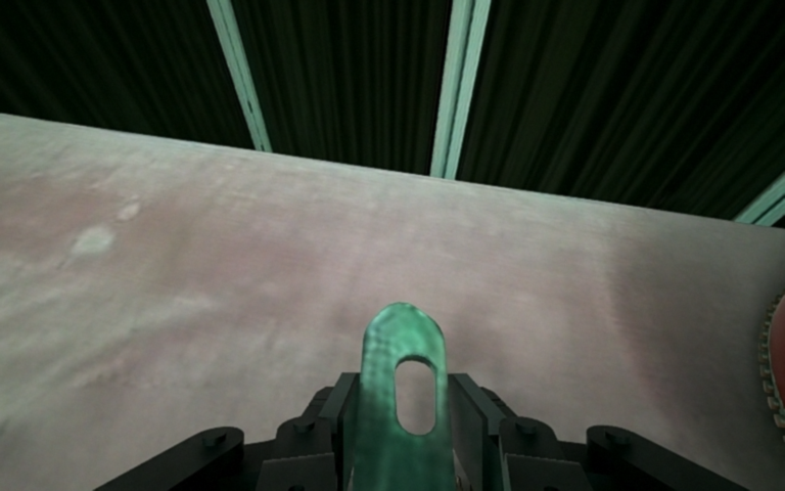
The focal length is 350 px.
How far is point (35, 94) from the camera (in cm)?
55.2
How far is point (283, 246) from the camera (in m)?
0.239
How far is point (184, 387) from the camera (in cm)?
17.9
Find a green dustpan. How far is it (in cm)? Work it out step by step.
Location: (394, 448)
Edges: (359, 396), (448, 396)
Span in pixels = 448 - 359 = 89 px
Physical span ≈ 2.8 cm
Distance = focal length × physical span / span in pixels = 350 × 2.8 / 89 = 11.0 cm
